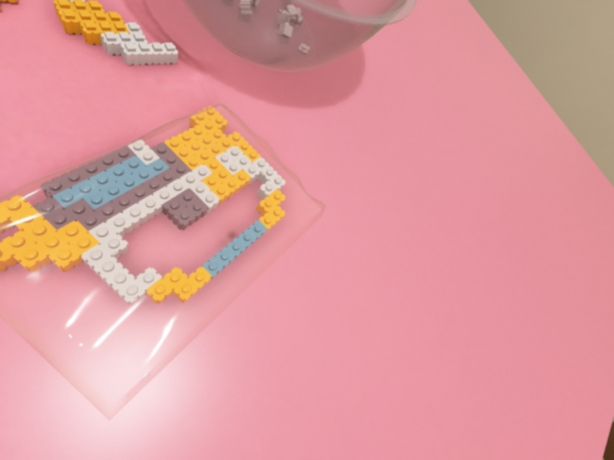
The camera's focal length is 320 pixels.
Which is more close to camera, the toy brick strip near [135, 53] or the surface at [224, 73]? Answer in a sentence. In the comparison between the toy brick strip near [135, 53] and the surface at [224, 73], the closer to the camera is the toy brick strip near [135, 53].
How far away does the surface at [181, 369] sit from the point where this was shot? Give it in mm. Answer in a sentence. The depth of the surface at [181, 369] is 110mm.
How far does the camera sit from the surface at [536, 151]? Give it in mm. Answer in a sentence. The depth of the surface at [536, 151] is 295mm.
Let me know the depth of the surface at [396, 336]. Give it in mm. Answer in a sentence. The surface at [396, 336] appears at a camera distance of 152mm.
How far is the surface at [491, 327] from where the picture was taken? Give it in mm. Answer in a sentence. The depth of the surface at [491, 327] is 183mm.
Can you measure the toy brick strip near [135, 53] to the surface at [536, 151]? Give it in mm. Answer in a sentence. The distance from the toy brick strip near [135, 53] to the surface at [536, 151] is 327mm.
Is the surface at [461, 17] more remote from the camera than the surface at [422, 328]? yep
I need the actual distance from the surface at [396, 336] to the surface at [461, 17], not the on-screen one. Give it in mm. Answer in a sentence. The distance separating the surface at [396, 336] and the surface at [461, 17] is roughly 353mm.
